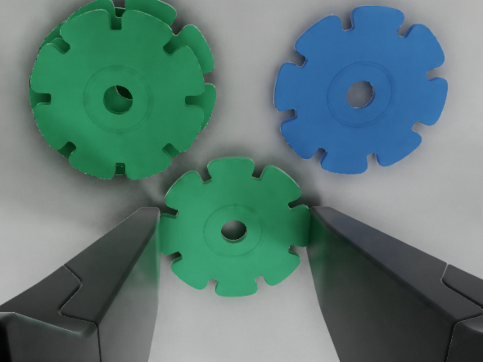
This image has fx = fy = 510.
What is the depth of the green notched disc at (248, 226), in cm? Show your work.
True size ≈ 3.2 cm
Edges: (160, 226), (309, 226)
Apparent size = 309 - 160 = 149 px
Depth = focal length · true size / apparent size = 510 · 3.2 / 149 = 11.0 cm
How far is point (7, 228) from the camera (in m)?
0.114
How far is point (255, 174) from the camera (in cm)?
10.9
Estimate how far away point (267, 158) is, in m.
0.107
